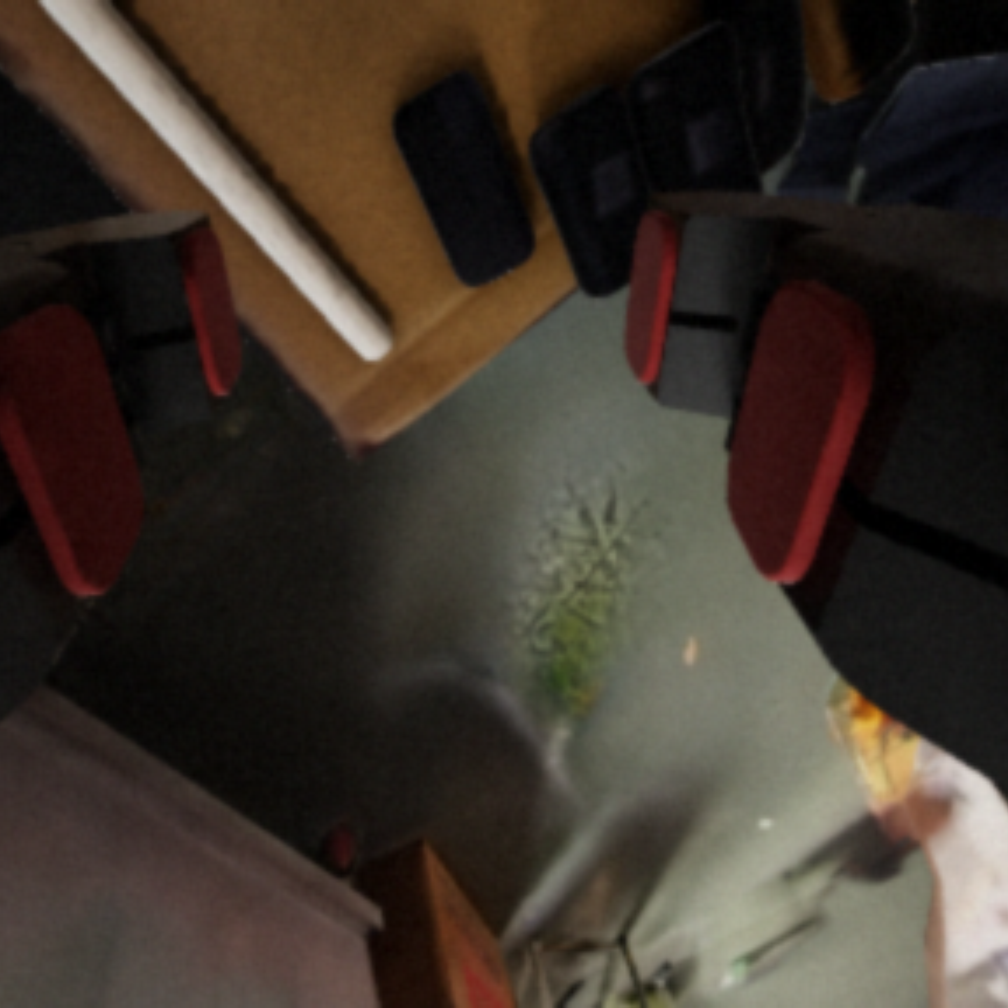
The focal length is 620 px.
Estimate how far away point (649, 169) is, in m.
0.253
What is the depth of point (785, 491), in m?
0.073
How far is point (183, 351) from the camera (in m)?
0.129
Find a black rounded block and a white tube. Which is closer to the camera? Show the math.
Black rounded block: at (600, 236), depth: about 25.6 cm
White tube: at (134, 75), depth: about 21.5 cm
Depths: 21.5 < 25.6
Closer: white tube
